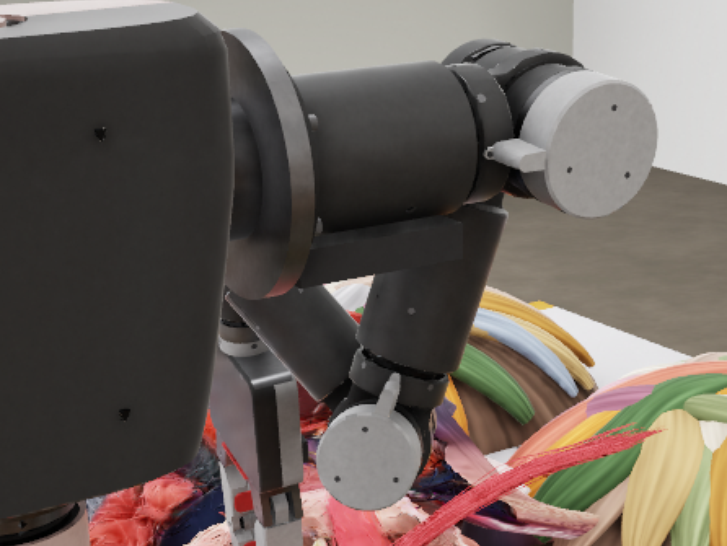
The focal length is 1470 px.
Prompt: How far from the camera would you say pixel (x=581, y=339) is?
a: 144 cm
b: 242 cm
Response: b: 242 cm

Prompt: Checking: how far is pixel (x=613, y=450) from my camera right now?
a: 394 cm
b: 145 cm
c: 239 cm
Response: b: 145 cm

Prompt: Would you say pixel (x=8, y=338) sits under 100 cm away from the camera?
a: Yes
b: No
Response: a: Yes

Prompt: Pixel (x=165, y=173) — depth?
a: 24 cm
b: 43 cm
c: 80 cm
Response: c: 80 cm

Prompt: Where along the depth axis is pixel (x=137, y=212), counting from the camera?
a: 18 cm
b: 49 cm
c: 79 cm
d: 30 cm
Response: c: 79 cm

Prompt: What's the 3D distance pixel (x=581, y=339) to pixel (x=449, y=294)?
a: 289 cm
b: 139 cm
c: 600 cm
d: 1248 cm
Response: b: 139 cm

Prompt: Give me the depth of pixel (x=449, y=294).
a: 449 cm
b: 219 cm
c: 924 cm
d: 106 cm
Response: d: 106 cm

Prompt: Distance of pixel (x=470, y=263) from the lens?
a: 54 cm
b: 106 cm
Response: b: 106 cm

